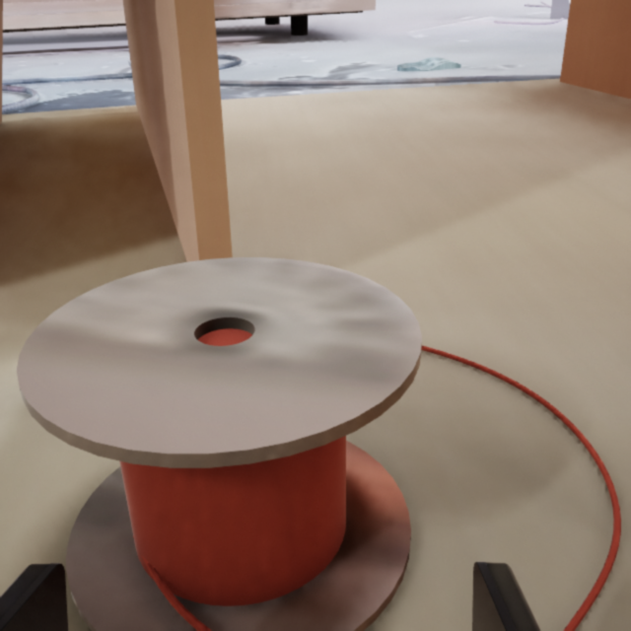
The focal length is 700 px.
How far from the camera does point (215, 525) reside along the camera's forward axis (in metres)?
0.194

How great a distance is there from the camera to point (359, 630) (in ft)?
0.662

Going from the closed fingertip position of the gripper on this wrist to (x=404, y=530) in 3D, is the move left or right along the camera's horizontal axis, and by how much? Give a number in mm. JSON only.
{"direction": "right", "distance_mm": 40}

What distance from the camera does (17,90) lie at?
1.214m

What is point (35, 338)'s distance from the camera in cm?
20.5

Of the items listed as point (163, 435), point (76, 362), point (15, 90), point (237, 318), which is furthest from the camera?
point (15, 90)

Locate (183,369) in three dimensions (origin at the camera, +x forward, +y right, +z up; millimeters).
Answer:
(188, -35, -14)

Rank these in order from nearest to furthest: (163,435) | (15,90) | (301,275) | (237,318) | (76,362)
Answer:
(163,435) → (76,362) → (237,318) → (301,275) → (15,90)

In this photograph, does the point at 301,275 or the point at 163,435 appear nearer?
the point at 163,435

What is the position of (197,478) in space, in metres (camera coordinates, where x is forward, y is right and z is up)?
(0.187, -0.032, -0.044)

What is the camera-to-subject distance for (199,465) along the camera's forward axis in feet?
0.514

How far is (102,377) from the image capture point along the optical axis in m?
0.185

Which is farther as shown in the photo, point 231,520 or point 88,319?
point 88,319

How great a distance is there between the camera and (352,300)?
224mm

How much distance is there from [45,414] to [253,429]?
0.052m

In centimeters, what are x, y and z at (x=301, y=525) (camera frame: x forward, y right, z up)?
(20.3, -0.4, -6.1)

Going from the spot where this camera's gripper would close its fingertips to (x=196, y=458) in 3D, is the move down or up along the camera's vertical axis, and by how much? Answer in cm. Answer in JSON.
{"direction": "up", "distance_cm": 2.8}

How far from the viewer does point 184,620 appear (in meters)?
0.204

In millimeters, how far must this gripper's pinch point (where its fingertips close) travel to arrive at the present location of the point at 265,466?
33

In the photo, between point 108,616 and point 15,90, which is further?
point 15,90

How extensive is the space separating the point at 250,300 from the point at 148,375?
51 mm

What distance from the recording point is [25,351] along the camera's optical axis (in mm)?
198

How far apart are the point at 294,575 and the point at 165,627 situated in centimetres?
4.0

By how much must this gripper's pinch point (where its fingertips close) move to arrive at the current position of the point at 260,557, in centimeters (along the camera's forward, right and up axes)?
(4.0, -0.6, -1.0)

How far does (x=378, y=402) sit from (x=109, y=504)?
0.414ft

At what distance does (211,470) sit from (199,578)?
0.041 m

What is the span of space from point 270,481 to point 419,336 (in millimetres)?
59
